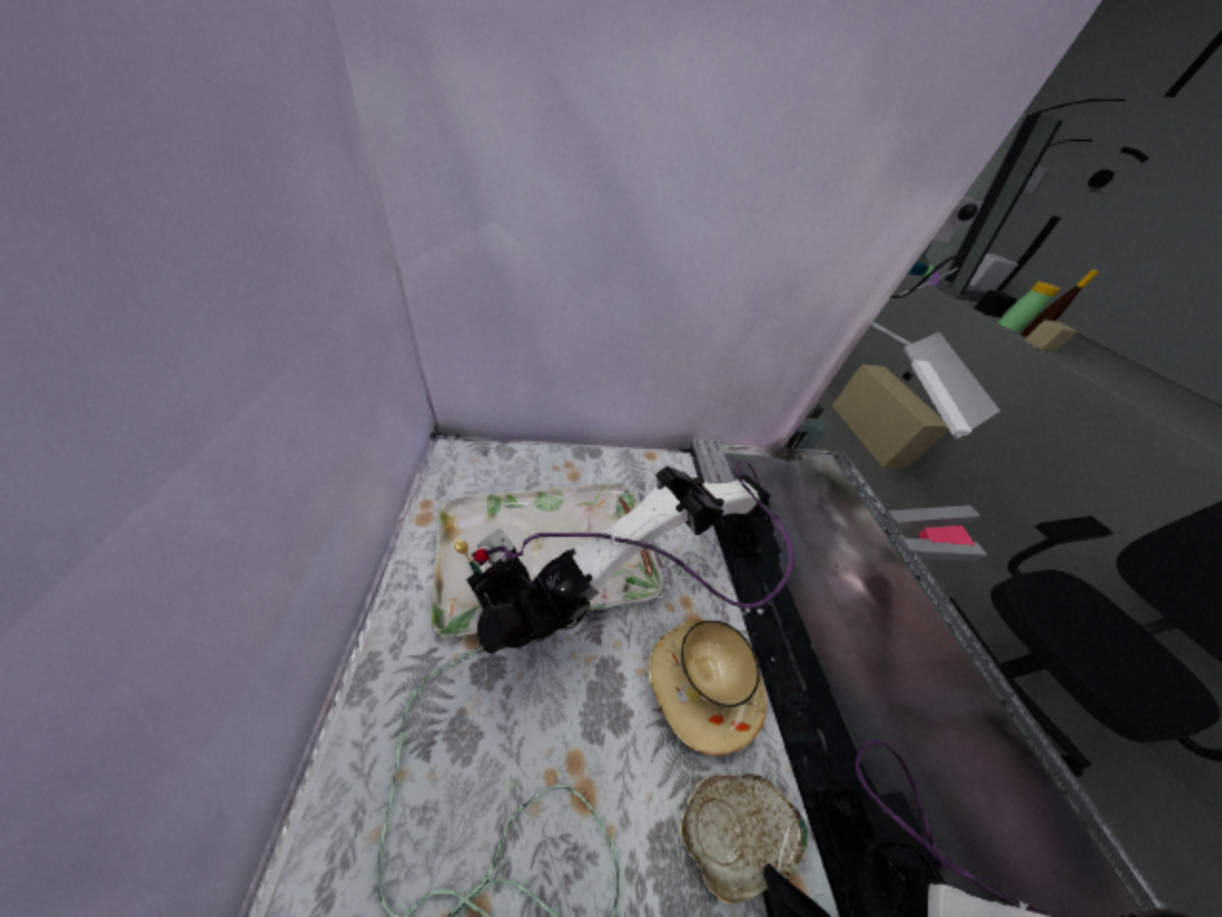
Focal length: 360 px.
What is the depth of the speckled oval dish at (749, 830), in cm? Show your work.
Physical span ≈ 16.6 cm
Edges: (693, 858), (790, 802)
Apparent span = √((790 - 693)² + (858 - 802)²) = 112 px
Depth = focal length · physical span / apparent span = 360 · 16.6 / 112 = 53.4 cm
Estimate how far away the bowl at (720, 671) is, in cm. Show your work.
Physical span ≈ 12.7 cm
Edges: (682, 663), (758, 663)
Apparent span = 758 - 682 = 76 px
Depth = focal length · physical span / apparent span = 360 · 12.7 / 76 = 60.2 cm
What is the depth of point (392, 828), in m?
0.474
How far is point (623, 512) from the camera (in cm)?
87.6
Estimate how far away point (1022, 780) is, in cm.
62.4
